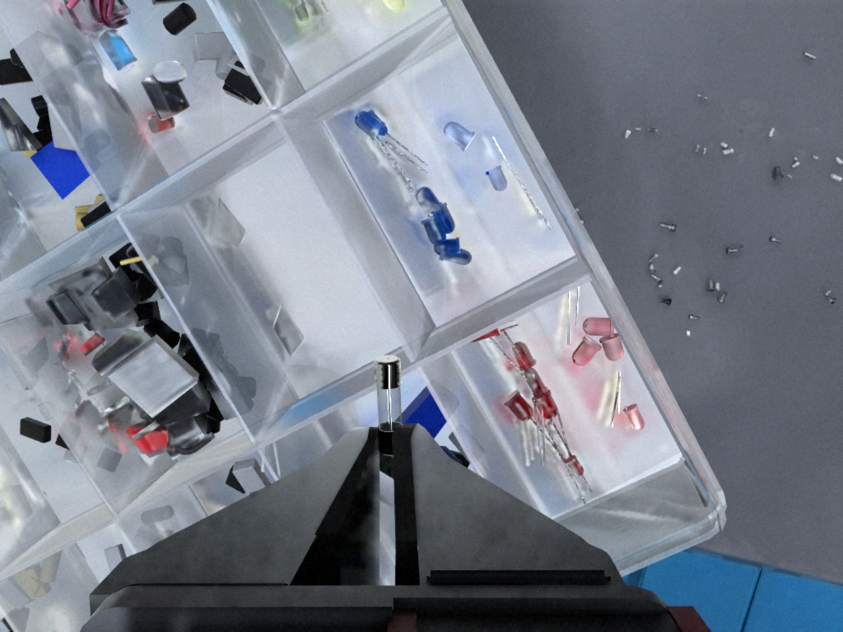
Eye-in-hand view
The red leds at pixel (513, 403) right of the gripper? Yes or no? -> Yes
Does the switches appear on the left or right relative to the tool tip? Answer in a sentence. -> To grasp the switches, the jaws have to slide left.
Give me the range from the camera to the small black block at pixel (27, 427). Answer in a sentence. -> The photo places the small black block at pixel (27, 427) at a depth of 24.9 cm.
